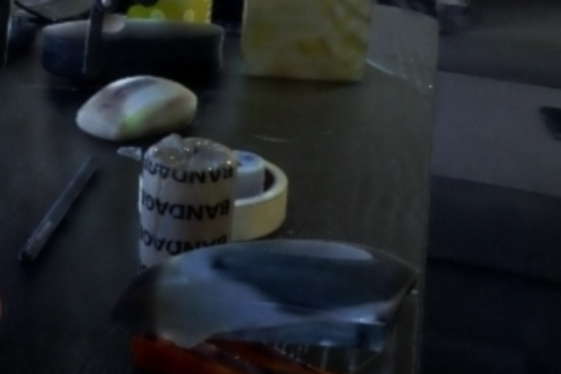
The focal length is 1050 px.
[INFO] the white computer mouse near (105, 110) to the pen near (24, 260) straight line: 22.0 cm
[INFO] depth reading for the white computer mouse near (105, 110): 78.8 cm
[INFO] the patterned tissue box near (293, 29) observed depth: 95.5 cm
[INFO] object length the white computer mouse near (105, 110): 9.3 cm
